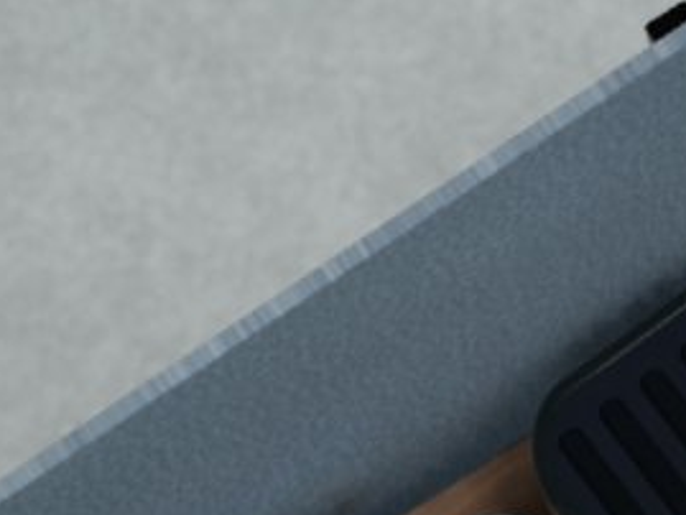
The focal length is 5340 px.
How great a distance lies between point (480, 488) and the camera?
2.48 meters

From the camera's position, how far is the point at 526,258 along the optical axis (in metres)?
2.32

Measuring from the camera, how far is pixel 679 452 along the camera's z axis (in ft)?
7.97

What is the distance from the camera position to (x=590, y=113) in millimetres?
2205

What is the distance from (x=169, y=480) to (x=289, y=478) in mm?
112

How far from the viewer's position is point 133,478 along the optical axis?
7.430 feet

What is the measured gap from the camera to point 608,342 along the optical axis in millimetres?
2511

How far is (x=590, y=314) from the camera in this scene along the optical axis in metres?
2.45

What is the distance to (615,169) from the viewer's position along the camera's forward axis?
2.29 metres

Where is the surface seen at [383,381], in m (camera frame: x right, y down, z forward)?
(0.018, 0.054, 2.355)

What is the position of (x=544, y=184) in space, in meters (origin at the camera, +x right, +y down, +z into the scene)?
(0.085, -0.031, 2.250)

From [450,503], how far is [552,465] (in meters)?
0.07

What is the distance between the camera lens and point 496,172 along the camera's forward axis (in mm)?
2199

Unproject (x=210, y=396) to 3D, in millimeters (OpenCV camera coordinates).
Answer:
(-55, 58, 2231)
